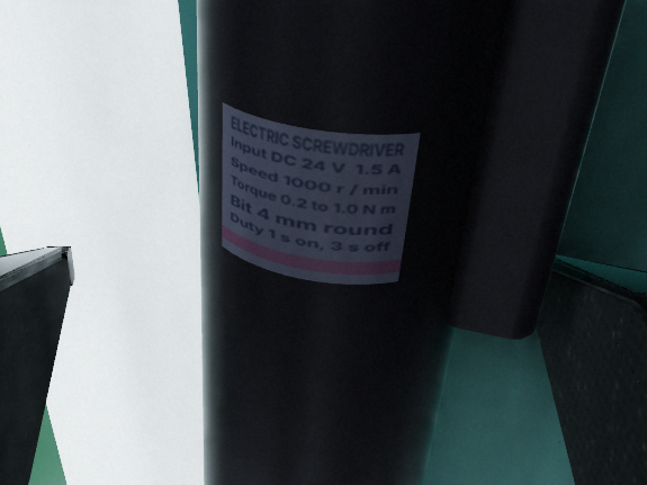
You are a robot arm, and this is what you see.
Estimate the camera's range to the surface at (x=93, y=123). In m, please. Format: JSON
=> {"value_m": 0.117}
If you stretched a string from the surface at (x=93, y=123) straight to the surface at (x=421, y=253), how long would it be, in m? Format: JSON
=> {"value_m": 0.062}
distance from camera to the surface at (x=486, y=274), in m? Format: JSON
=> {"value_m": 0.086}
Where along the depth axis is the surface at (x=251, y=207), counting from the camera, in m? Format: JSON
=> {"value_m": 0.078}
